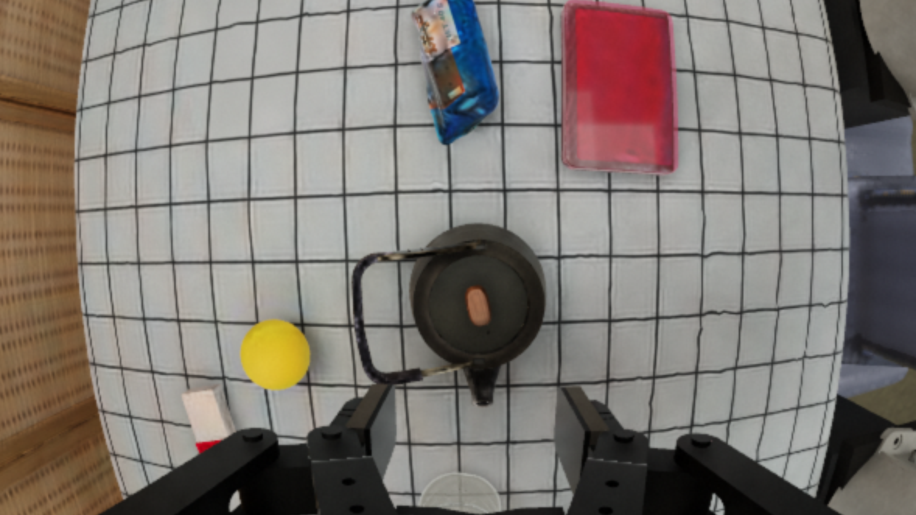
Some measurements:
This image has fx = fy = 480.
From fingertips to the yellow ball seen at (286, 355), what's the distance? Reply in plain English.
The distance from the fingertips to the yellow ball seen at (286, 355) is 19.9 centimeters.
With respect to the gripper, is the blue snack packet seen at (447, 11) located on the left or on the right? Reply in plain English.
For alignment with the blue snack packet seen at (447, 11), the direction of travel is left.
Work out how the tool tip must move in its own frame to touch the black lid seen at (470, 297). Reply in plain English.
The move that takes the tool tip to the black lid seen at (470, 297), in its own frame, is 0.2 centimeters left, 1.7 centimeters up and 13.3 centimeters forward.
to point at the red flat case seen at (636, 120) how must the gripper move in left right and up down
Reply in plain English.
The in-plane displacement between the gripper axis and the red flat case seen at (636, 120) amounts to 11.5 centimeters right and 13.2 centimeters up.
To line the hand up with the black kettle seen at (481, 235), how far left or right, and how far up or down? Reply in plain English.
To aim the arm at the black kettle seen at (481, 235), jog it 0.4 centimeters right and 5.2 centimeters up.
Which way is the surface at (574, 358) from the fingertips, left or right, and how far? Reply in plain English.
The side offset from the fingertips to the surface at (574, 358) works out to 7.5 centimeters right.
